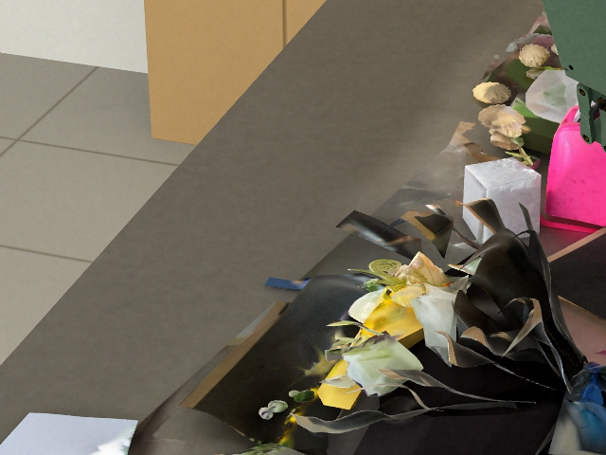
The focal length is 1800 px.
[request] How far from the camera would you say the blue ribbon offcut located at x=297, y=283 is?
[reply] It's roughly 1.43 metres from the lens.
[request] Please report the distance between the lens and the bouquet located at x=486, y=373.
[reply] It's roughly 1.20 metres from the lens.
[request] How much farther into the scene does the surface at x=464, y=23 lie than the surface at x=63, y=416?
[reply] About 0.62 metres.
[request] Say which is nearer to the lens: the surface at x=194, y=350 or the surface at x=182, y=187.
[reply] The surface at x=194, y=350 is closer.
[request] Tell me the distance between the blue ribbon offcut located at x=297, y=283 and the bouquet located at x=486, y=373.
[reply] Just about 0.27 metres.
